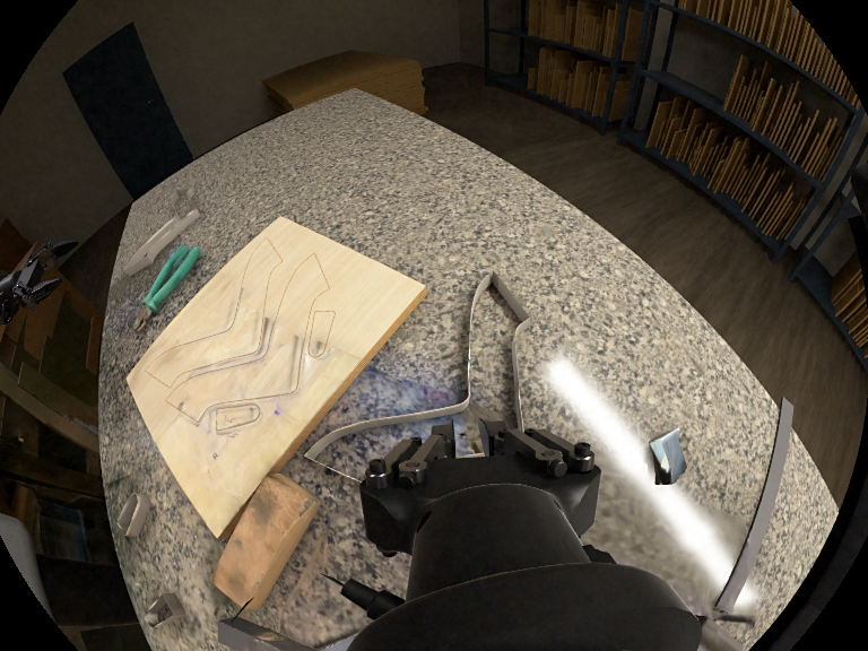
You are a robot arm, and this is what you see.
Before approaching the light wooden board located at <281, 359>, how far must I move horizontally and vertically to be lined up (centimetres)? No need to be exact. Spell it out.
Left by eighteen centimetres, up by three centimetres

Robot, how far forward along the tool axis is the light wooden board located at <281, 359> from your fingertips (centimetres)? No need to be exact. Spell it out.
Eight centimetres

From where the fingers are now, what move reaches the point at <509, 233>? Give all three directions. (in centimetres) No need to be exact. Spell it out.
Right by seven centimetres, up by eighteen centimetres, forward by eighteen centimetres

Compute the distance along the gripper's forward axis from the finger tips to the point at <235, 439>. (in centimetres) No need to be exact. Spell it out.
Three centimetres

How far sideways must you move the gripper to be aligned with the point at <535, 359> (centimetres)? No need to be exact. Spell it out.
Right by seven centimetres

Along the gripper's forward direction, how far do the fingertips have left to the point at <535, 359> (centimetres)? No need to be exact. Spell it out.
Eight centimetres

